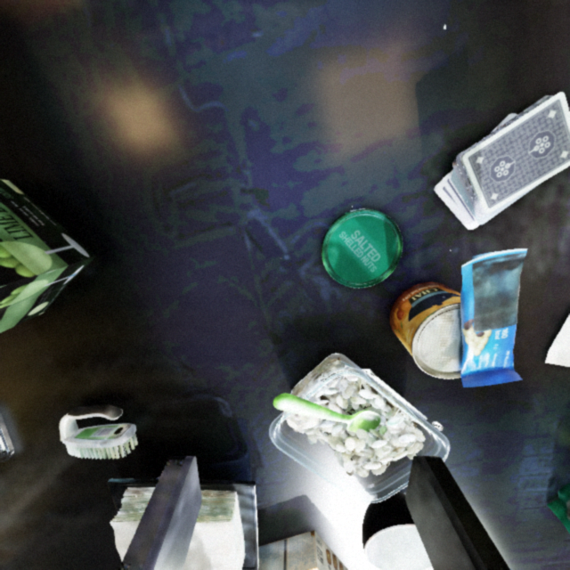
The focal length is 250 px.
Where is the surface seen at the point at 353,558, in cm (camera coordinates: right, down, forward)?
(13.0, 52.4, 47.3)

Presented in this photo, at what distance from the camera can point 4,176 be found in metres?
0.263

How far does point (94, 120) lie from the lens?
0.243m

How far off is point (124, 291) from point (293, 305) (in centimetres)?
20.8

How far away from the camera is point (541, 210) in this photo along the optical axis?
0.844ft

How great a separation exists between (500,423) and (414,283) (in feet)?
0.857

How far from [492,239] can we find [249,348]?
30.8cm

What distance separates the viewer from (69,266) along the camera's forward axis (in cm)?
25.5

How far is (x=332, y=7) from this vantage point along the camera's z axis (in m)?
0.209

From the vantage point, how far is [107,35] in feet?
0.723

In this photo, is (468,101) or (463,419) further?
(463,419)

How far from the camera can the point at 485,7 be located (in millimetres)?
206

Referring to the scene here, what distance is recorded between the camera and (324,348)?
321 mm

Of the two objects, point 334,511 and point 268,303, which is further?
point 334,511

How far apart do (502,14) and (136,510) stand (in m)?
0.674

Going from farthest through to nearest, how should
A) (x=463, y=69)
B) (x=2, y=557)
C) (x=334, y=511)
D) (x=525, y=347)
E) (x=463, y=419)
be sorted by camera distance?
(x=2, y=557), (x=334, y=511), (x=463, y=419), (x=525, y=347), (x=463, y=69)

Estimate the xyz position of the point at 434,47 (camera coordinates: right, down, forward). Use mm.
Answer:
(130, -208, 216)
